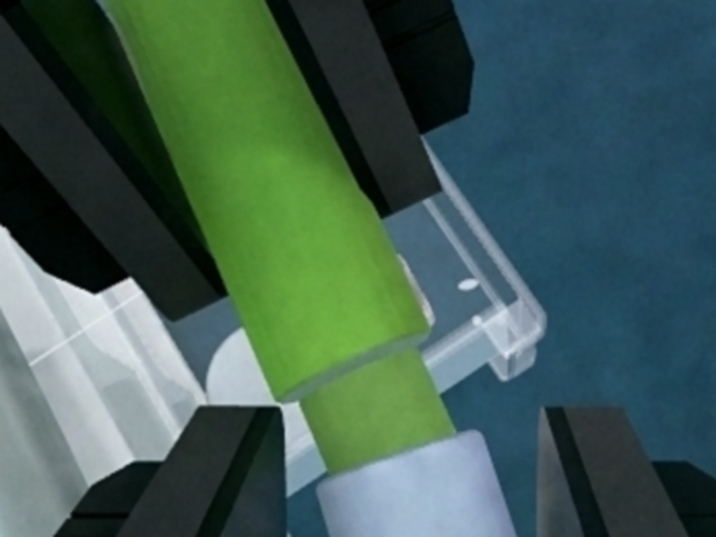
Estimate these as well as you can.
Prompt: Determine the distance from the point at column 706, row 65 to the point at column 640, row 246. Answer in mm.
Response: It comes to 71 millimetres.

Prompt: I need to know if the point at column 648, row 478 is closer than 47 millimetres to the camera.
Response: No

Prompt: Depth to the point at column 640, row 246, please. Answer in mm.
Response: Maybe 405 millimetres.

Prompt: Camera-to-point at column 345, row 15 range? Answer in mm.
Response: It's 91 millimetres away.

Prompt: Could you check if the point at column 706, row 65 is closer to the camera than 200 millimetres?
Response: No

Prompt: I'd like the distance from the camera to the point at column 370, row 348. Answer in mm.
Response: Maybe 97 millimetres.

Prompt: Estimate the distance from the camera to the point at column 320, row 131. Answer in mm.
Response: It's about 103 millimetres away.

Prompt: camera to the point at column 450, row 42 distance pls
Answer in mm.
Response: It's about 100 millimetres away.

